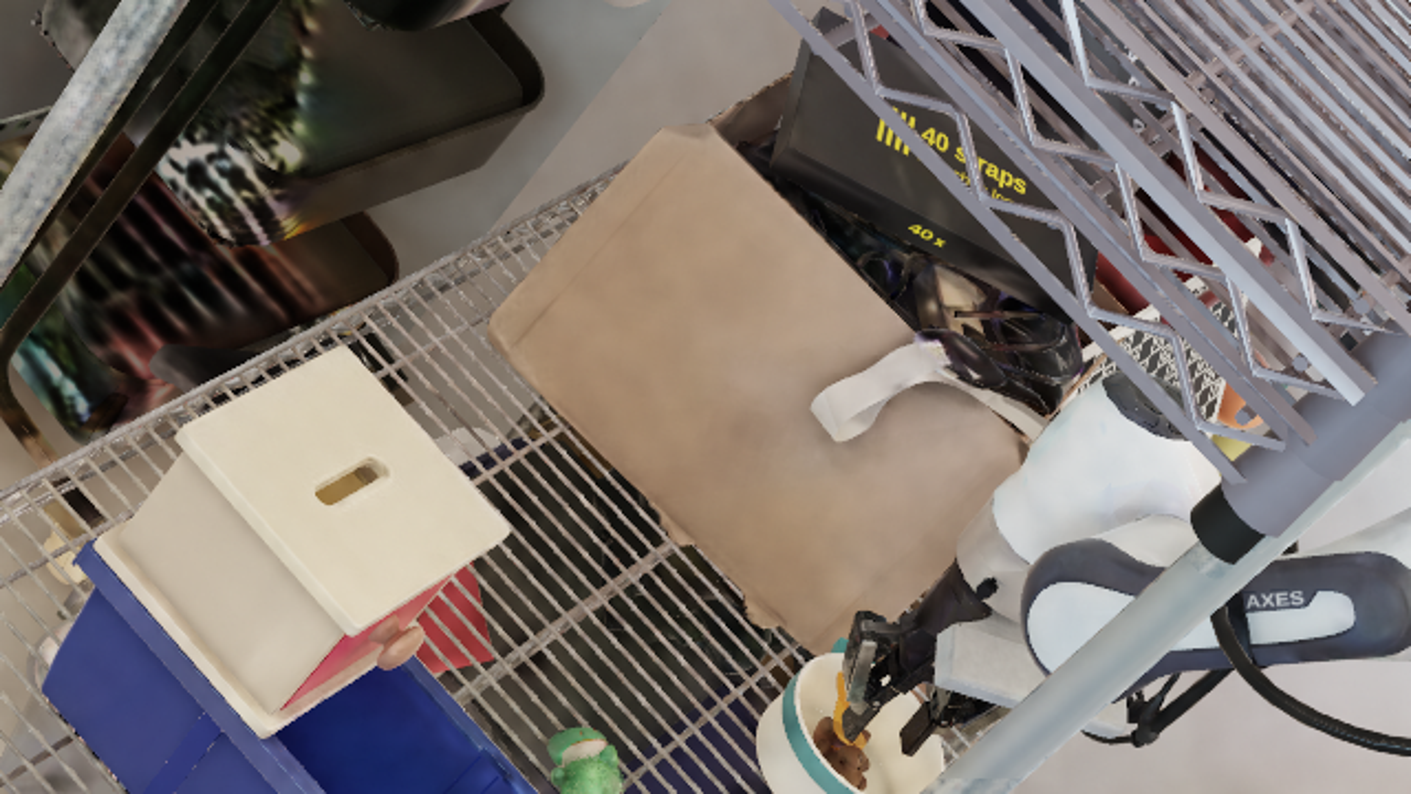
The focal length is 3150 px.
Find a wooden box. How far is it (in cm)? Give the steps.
Pixel: (287, 532)
Edges: (179, 646), (422, 430)
Apparent size = √((422 − 179)² + (646 − 430)²) = 325 px
Real size ≈ 18.5 cm
Distance = focal length × real size / apparent size = 3150 × 18.5 / 325 = 179.3 cm
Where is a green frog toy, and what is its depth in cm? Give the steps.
Pixel: (598, 773)
Edges: (553, 760), (616, 760)
Apparent size = 616 − 553 = 63 px
Real size ≈ 4.2 cm
Distance = focal length × real size / apparent size = 3150 × 4.2 / 63 = 210.0 cm
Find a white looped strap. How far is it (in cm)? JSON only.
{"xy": [856, 393], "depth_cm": 221.6}
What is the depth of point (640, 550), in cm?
268.1
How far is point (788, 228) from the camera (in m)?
2.255
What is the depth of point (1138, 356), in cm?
245.1
